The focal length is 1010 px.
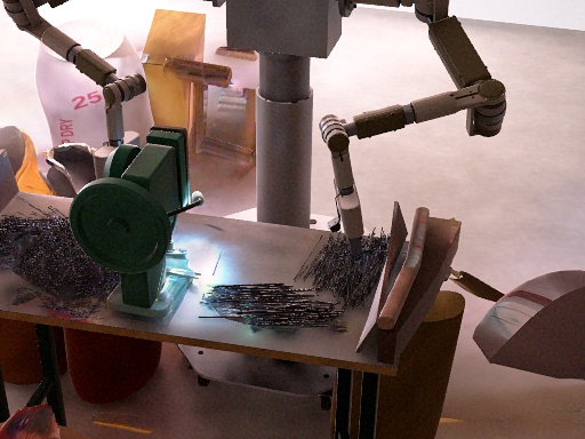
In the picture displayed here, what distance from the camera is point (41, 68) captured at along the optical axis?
12.572 feet

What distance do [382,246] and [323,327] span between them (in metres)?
0.320

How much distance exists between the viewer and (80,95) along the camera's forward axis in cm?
383.1

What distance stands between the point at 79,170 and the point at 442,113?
1.228m

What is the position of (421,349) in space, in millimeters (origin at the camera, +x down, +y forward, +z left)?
(335, 2598, -332)

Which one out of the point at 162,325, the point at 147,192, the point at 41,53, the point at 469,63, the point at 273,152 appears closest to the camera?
the point at 147,192

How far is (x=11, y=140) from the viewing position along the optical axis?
3.113 metres

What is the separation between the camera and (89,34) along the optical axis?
3.937 m

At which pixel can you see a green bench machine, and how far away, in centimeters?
(111,231), 208.9 centimeters

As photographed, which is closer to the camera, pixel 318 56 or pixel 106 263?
pixel 106 263

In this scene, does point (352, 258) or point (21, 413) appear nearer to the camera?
point (21, 413)

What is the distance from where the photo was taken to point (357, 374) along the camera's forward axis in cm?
265.2

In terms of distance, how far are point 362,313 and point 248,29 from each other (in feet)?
2.651

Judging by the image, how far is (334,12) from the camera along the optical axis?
2556 mm

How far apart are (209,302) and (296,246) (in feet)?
1.004

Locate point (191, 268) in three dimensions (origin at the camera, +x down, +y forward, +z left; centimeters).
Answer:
(11.6, 240.8, 24.2)

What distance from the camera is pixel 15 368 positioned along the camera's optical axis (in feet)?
10.050

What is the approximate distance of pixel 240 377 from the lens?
2.915 m
